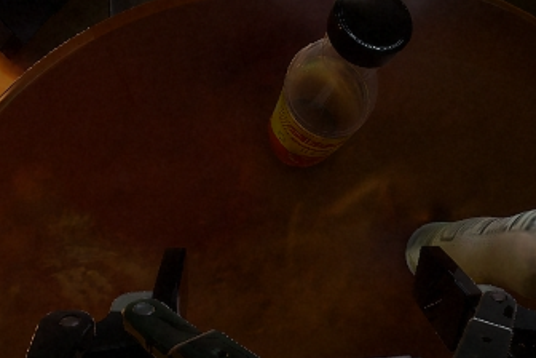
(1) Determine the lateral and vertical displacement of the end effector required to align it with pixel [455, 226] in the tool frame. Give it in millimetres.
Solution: 137 mm to the right; 40 mm down
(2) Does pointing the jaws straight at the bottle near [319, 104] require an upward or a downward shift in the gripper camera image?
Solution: up
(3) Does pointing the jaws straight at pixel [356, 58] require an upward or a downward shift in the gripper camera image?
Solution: up
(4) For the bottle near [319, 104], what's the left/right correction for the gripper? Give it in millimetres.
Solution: 23 mm to the right
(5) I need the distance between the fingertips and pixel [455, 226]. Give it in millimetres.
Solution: about 188 mm
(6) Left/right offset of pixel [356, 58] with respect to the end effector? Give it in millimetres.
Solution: 27 mm to the right
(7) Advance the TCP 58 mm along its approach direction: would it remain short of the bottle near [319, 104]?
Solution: yes
